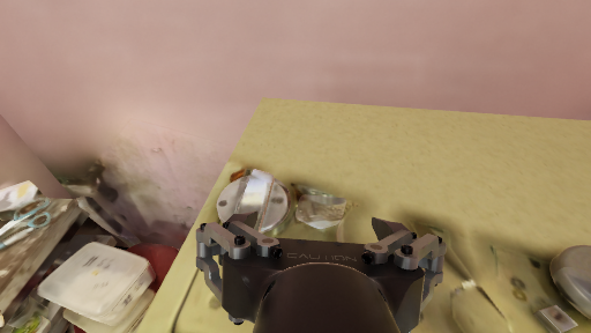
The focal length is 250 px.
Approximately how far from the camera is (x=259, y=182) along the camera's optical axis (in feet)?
0.942

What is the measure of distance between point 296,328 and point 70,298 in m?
0.952

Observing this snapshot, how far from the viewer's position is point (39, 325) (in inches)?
30.51

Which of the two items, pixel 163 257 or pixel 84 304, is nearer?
pixel 84 304

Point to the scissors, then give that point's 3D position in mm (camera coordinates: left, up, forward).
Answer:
(31, 224), at (776, -172, 748)

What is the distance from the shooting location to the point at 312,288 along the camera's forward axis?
76mm

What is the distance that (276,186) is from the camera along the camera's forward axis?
30.3 cm

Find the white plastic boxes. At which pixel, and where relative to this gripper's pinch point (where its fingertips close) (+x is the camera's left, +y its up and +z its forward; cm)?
(97, 281), offset (59.3, -29.0, 50.5)

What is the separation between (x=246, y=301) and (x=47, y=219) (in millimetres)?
986

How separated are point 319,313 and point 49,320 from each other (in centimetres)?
118.9

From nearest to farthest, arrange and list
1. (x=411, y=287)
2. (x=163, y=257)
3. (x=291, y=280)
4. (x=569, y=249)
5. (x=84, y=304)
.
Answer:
(x=291, y=280) < (x=411, y=287) < (x=569, y=249) < (x=84, y=304) < (x=163, y=257)

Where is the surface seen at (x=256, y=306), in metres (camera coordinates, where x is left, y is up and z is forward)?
(0.015, -0.055, 0.099)

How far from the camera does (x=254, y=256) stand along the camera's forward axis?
0.119 meters

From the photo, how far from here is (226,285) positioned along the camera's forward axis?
11.4 cm

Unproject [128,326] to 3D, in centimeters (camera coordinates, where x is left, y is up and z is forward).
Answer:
(48.8, -46.8, 74.4)

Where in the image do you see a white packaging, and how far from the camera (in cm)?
(12, 204), 76.8 cm

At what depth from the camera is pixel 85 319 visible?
0.750 m

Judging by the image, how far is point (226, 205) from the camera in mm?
281

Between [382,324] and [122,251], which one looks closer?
[382,324]

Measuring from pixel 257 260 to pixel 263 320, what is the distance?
4.2cm
